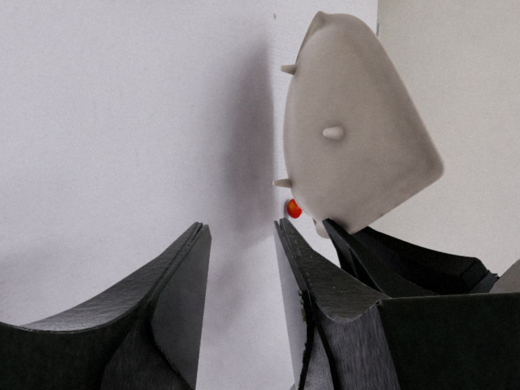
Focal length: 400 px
For this image, determine the depth of the triangular dish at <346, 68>. A rough figure will do.
about 11 inches

my fingertips and pixel <369, 212>, less than 10 inches apart? (yes/no)
yes

How far is pixel <248, 309> from me, looking through this camera? A rough figure will do.
about 18 inches

Along the line the hand is pointing, how far ahead of the fingertips does pixel <470, 266> lie? A rough figure will do.
about 1 inch

Is the triangular dish further left than the gripper is? (yes/no)
no

Should the hand be moved left or right to match up with pixel <470, 266>?
right

